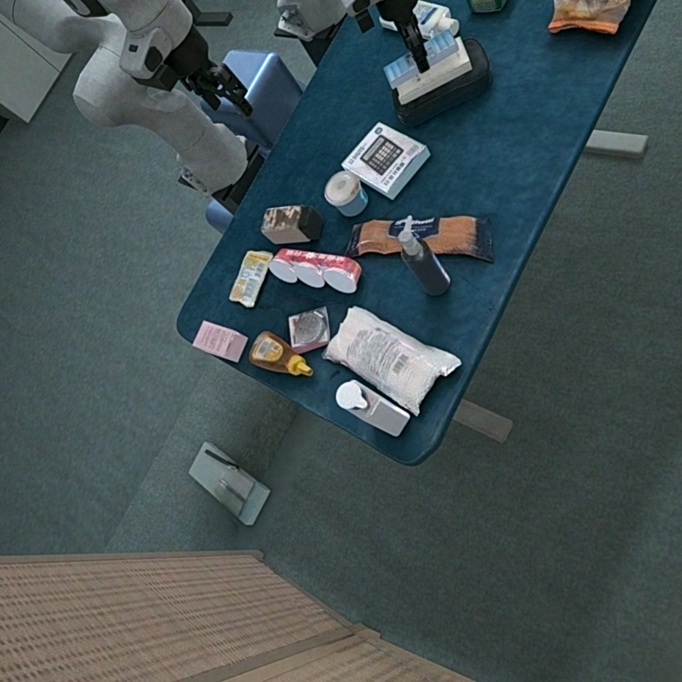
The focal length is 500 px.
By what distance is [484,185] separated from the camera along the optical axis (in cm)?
95.1

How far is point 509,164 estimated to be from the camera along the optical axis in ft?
3.09

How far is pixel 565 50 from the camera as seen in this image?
38.25 inches

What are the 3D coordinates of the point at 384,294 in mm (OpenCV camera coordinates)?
(85, -89, 969)

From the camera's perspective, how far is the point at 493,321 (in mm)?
856

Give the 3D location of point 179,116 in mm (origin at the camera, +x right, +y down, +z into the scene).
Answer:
(-356, -497, 1111)

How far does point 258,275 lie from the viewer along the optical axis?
111.8 centimetres

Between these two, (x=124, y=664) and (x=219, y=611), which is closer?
(x=124, y=664)

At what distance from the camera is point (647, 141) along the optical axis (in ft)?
5.18

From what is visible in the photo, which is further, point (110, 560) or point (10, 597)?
point (110, 560)

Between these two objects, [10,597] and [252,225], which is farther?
[252,225]

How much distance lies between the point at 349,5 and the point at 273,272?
506 mm

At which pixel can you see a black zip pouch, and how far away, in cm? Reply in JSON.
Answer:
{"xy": [468, 82], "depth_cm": 100.3}

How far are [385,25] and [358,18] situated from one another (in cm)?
39.3

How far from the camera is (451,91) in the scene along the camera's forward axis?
1014mm

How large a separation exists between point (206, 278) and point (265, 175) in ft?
0.97

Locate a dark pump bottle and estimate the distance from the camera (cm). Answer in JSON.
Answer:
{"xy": [423, 270], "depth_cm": 83.4}

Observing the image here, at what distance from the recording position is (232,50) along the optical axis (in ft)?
4.73

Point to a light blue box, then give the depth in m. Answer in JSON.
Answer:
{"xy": [444, 49], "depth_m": 0.977}

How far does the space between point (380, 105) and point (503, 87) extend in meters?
0.28
